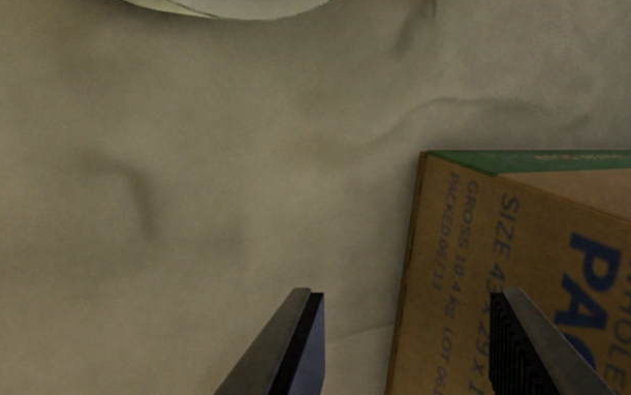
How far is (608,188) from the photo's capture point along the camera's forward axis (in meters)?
0.220

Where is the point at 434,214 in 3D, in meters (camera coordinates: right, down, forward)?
(0.050, 0.007, 0.253)

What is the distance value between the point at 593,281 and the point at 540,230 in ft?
0.084

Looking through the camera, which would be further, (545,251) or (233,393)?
(545,251)

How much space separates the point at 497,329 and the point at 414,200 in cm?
14.2

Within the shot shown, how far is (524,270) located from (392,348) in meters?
0.092

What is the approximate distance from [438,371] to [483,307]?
0.136 ft

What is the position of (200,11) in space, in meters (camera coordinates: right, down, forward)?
(-0.026, -0.043, 0.143)

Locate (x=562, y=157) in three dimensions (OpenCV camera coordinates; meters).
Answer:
(0.119, -0.019, 0.281)

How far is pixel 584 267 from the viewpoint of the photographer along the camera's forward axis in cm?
19.1

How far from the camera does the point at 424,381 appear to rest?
10.39 inches

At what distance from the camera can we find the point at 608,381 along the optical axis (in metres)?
0.186

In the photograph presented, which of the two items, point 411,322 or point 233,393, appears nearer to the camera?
point 233,393

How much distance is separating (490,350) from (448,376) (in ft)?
0.400

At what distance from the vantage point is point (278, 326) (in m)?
0.119

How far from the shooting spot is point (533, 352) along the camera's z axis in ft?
0.339

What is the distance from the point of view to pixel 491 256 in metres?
0.227

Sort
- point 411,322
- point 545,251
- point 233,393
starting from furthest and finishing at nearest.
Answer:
point 411,322 → point 545,251 → point 233,393

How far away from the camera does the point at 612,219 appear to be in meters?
0.182

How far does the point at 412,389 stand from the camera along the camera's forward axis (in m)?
0.272

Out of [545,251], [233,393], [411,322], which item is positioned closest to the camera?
[233,393]

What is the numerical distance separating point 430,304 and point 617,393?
0.291 ft
